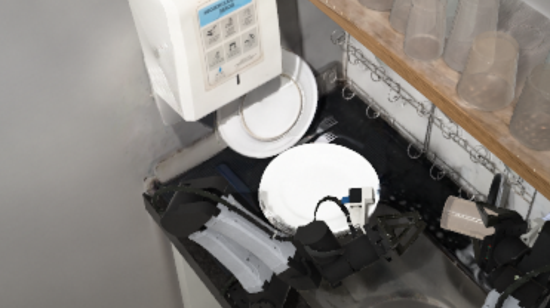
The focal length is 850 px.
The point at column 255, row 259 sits 1.67 m from the camera.
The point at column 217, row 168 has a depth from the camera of 2.10 m.
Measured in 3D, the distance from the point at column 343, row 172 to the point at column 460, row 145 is 0.28 m.
